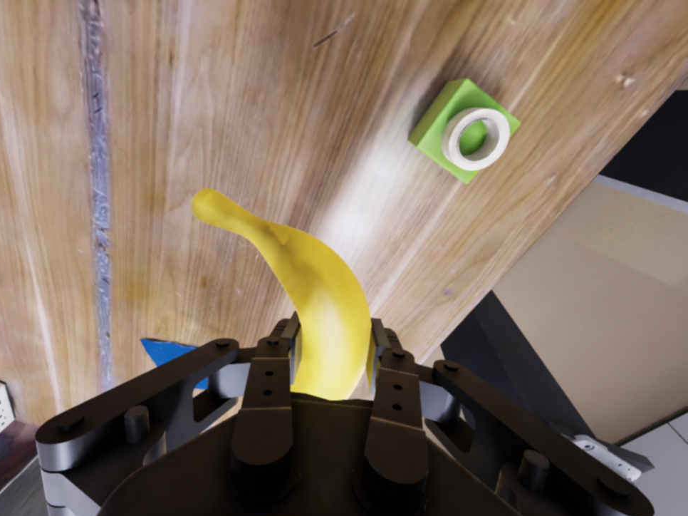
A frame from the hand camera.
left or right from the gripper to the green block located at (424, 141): right
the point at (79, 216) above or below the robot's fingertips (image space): above
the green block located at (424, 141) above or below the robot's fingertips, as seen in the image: above
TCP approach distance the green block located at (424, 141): 10.4 cm
